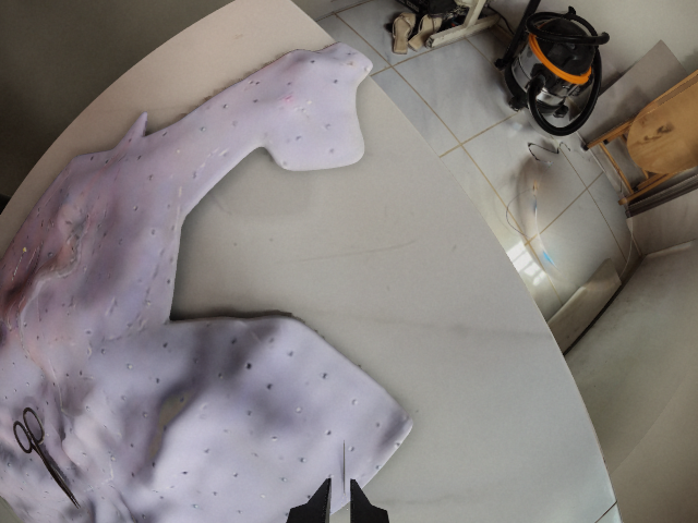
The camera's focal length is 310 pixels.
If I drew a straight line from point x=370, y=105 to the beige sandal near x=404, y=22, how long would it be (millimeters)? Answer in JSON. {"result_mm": 1368}
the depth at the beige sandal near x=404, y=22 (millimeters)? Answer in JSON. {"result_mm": 1103}
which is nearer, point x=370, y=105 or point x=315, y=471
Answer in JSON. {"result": "point x=315, y=471"}
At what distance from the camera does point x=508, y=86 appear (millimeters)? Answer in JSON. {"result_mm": 1067}
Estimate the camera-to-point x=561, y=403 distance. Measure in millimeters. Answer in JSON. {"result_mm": 158}
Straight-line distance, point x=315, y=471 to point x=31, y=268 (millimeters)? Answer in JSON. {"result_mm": 244}
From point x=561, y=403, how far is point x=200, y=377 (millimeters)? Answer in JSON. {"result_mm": 220}
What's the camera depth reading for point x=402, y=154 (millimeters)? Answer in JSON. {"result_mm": 173}
